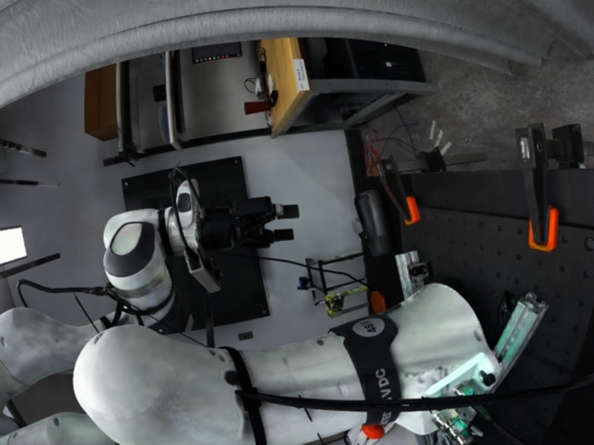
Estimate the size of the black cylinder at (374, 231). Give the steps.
Real size ≈ 11.2 cm
Opposite edges: (363, 192), (381, 254)
Size in the image = √((381 - 363)² + (254 - 192)²) = 65 px
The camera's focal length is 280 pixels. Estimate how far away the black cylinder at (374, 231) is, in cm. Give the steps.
Distance = focal length × real size / size in the image = 280 × 11.2 / 65 = 48.2 cm
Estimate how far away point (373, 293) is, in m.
0.58
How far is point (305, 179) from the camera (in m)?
2.09
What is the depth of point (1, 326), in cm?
20.0
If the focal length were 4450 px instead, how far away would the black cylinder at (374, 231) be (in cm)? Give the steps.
Distance = focal length × real size / size in the image = 4450 × 11.2 / 65 = 766.8 cm
